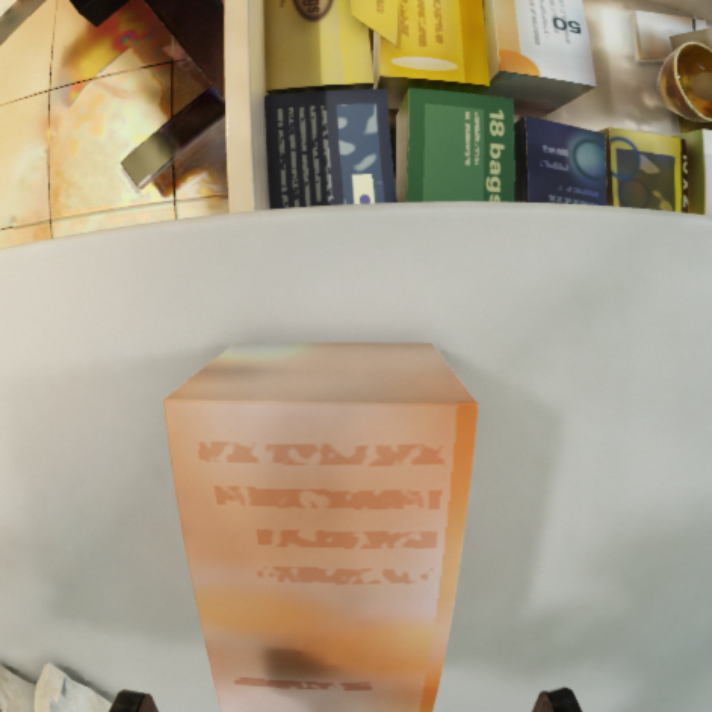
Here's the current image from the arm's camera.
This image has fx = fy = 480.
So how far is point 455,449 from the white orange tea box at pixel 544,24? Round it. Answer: approximately 29 centimeters
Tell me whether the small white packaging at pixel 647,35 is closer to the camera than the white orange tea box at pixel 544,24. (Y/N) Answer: N
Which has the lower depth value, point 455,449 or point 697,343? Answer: point 455,449
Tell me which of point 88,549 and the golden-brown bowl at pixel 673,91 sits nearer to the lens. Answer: point 88,549
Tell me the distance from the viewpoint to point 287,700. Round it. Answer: approximately 12 centimeters
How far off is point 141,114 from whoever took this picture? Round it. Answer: approximately 96 centimeters
